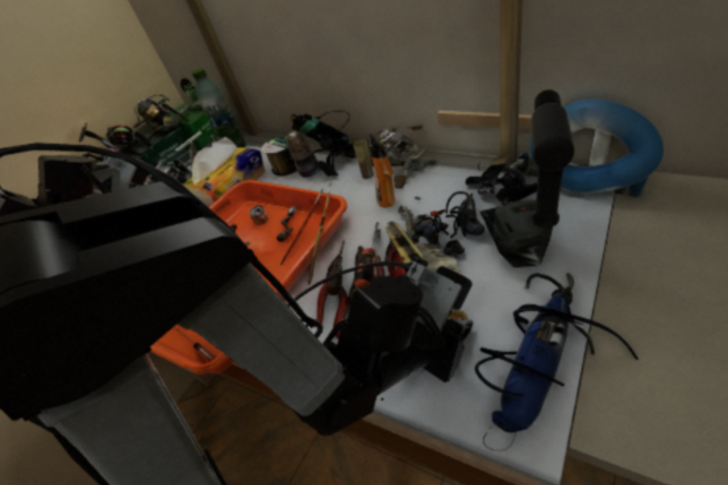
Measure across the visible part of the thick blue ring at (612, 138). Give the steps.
Real size ≈ 14.9 cm
Endpoints: (611, 190), (614, 101)
Apparent size = √((614 − 611)² + (190 − 101)²) = 89 px
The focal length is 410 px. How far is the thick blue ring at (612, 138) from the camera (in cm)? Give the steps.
Distance = focal length × real size ÷ apparent size = 410 × 14.9 ÷ 89 = 68.6 cm
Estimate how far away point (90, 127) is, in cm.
105.3
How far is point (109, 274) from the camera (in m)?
0.18
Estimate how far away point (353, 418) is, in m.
0.39
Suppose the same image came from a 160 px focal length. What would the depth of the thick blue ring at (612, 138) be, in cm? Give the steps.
Distance = focal length × real size ÷ apparent size = 160 × 14.9 ÷ 89 = 26.8 cm
